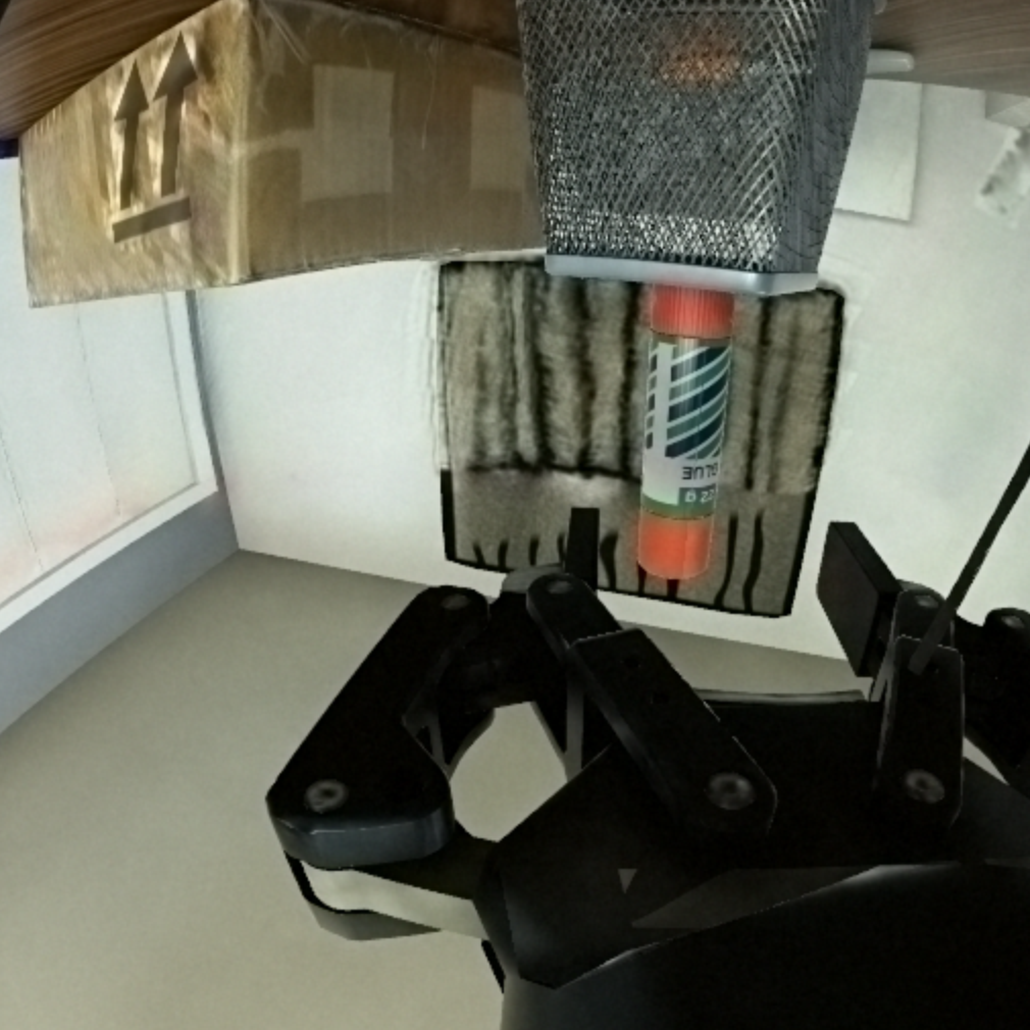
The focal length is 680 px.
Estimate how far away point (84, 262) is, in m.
0.228
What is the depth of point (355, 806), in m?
0.076
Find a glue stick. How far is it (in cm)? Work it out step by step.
Position in the image: (696, 398)
Opposite edges: (647, 399), (725, 405)
Size in pixels = √((725 - 647)² + (405 - 399)²) = 78 px
True size ≈ 2.5 cm
Distance from the camera = focal length · true size / size in pixels = 680 · 2.5 / 78 = 21.8 cm
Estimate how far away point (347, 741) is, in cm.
8.6
